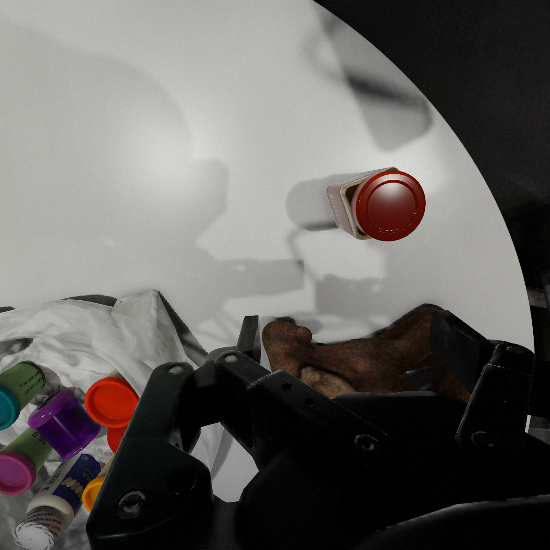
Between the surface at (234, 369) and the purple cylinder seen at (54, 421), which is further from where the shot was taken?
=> the purple cylinder seen at (54, 421)
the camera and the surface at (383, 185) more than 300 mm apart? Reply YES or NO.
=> NO
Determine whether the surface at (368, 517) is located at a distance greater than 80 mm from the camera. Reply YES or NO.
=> NO
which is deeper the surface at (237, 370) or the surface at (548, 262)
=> the surface at (548, 262)
